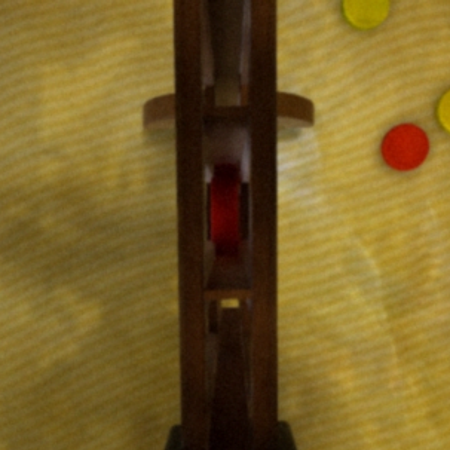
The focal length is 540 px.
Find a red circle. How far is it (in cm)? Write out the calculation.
Position in the image: (407, 147)
Edges: (380, 147), (428, 147)
Size in pixels = 428 - 380 = 48 px
Real size ≈ 3.3 cm
Distance = focal length × real size / size in pixels = 540 × 3.3 / 48 = 37.1 cm
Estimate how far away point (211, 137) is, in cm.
12.9
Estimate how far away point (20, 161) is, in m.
0.381
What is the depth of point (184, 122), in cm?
10.1
